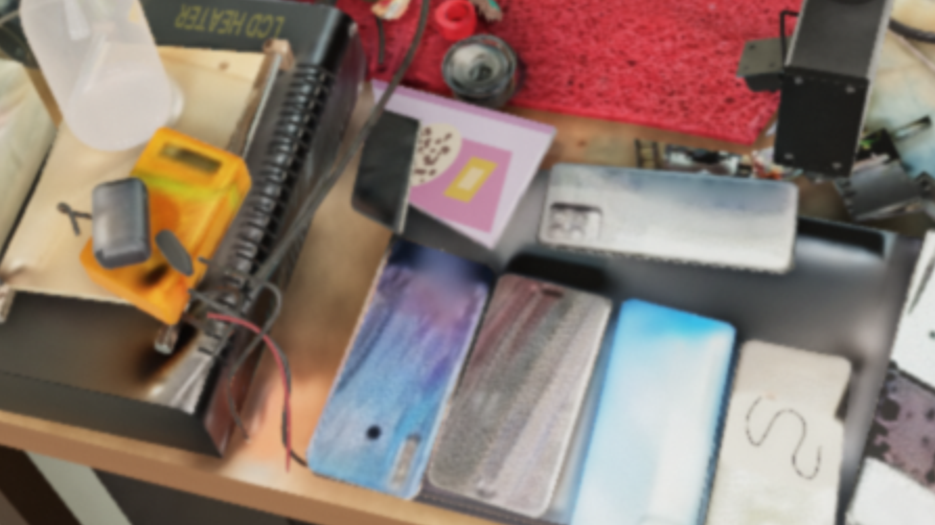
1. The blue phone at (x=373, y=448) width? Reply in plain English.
Measured across, the blue phone at (x=373, y=448) comes to 0.080 m.
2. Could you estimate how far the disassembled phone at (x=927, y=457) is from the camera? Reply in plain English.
The disassembled phone at (x=927, y=457) appears at a camera distance of 0.998 m.
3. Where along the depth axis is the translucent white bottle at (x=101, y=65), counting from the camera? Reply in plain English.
The camera depth at the translucent white bottle at (x=101, y=65) is 1.086 m.
